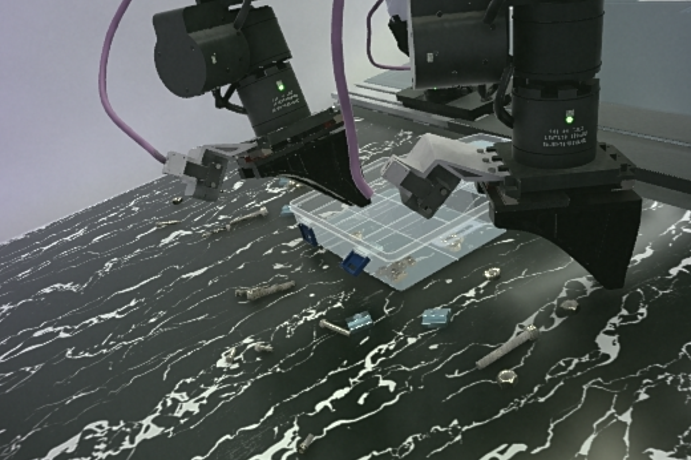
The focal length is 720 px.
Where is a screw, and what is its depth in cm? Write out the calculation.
Pixel: (532, 333)
Edges: (475, 363), (536, 329)
Apparent span = sqrt((536 - 475)^2 + (363 - 329)^2) = 70 px
True span ≈ 5.1 cm
Distance from the camera = focal length * true span / apparent span = 720 * 5.1 / 70 = 52.5 cm
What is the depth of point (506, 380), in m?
0.468
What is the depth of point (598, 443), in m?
0.410
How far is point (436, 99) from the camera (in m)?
1.006
